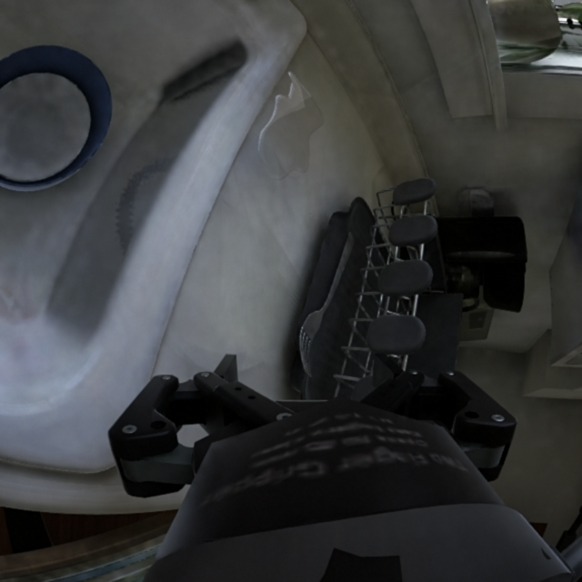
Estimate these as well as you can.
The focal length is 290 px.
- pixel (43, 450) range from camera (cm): 10
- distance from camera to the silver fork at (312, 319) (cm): 30
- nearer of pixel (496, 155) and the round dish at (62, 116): round dish at (62, 116)
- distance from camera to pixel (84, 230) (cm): 23
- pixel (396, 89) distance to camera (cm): 42
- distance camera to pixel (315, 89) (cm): 34
